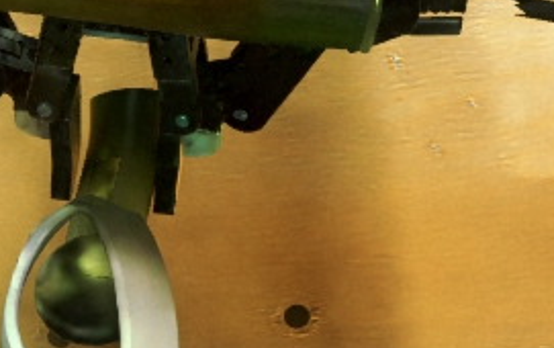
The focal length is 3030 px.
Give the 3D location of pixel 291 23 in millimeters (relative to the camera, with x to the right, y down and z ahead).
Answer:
(4, -38, 774)

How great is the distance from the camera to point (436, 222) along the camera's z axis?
3.421 feet

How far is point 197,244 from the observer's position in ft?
3.39

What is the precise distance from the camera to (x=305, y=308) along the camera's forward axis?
40.35 inches

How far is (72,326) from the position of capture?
3.066ft

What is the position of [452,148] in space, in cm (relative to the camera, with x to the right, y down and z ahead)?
(6.1, -0.9, 105.6)

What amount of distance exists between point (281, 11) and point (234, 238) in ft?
0.90

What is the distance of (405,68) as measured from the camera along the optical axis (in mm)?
1071

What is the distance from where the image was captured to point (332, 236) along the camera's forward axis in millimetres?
1038

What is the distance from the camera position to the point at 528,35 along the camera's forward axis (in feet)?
3.54

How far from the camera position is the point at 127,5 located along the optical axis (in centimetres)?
77.4

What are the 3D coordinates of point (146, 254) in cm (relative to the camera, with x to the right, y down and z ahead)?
(-4.0, 2.5, 92.3)

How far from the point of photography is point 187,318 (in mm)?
1021
